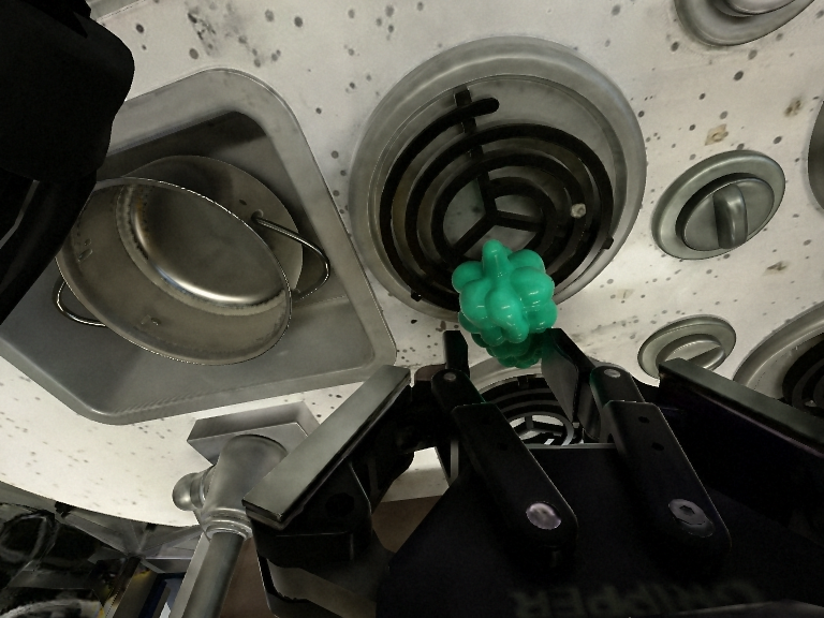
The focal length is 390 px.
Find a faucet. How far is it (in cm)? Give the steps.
Location: (212, 588)
Edge pixels: (198, 571), (230, 583)
Apparent size = √((230 - 198)² + (583 - 571)²) = 34 px
Physical size ≈ 2.0 cm
Depth = focal length × physical size / apparent size = 390 × 2.0 / 34 = 22.9 cm
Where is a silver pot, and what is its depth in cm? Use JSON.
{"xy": [232, 260], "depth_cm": 28.6}
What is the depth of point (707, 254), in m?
0.195
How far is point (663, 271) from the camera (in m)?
0.208
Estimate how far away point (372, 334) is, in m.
0.236
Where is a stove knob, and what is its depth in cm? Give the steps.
Location: (712, 221)
Edge pixels: (700, 188), (748, 236)
Apparent size = √((748 - 700)² + (236 - 188)²) = 68 px
Physical size ≈ 3.0 cm
Depth = focal length × physical size / apparent size = 390 × 3.0 / 68 = 17.2 cm
